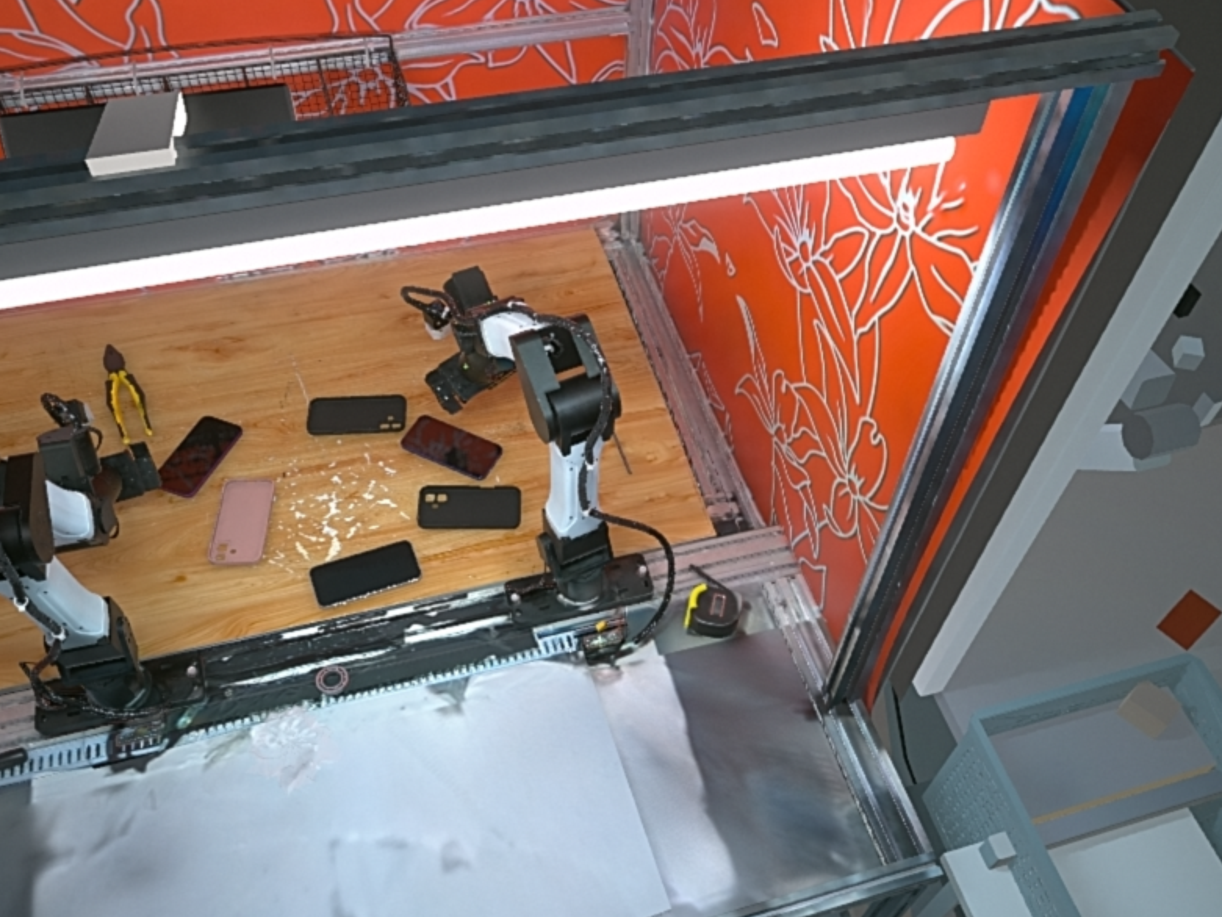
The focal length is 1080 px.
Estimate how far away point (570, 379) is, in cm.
120.1
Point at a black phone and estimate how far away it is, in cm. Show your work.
Location: (438, 448)
Endpoints: (408, 429), (494, 464)
Size in the image = √((494 - 408)² + (464 - 429)²) = 93 px
True size ≈ 14.9 cm
Distance from the camera = focal length · true size / size in the image = 1080 · 14.9 / 93 = 173.0 cm
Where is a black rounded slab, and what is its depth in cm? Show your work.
Location: (492, 501)
Endpoints: (417, 507), (520, 507)
Size in the image = 520 - 417 = 103 px
True size ≈ 15.1 cm
Distance from the camera = focal length · true size / size in the image = 1080 · 15.1 / 103 = 158.3 cm
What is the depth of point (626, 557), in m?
1.537
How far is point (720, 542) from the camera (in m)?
1.587
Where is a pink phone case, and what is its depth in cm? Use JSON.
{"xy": [238, 531], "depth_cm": 155.2}
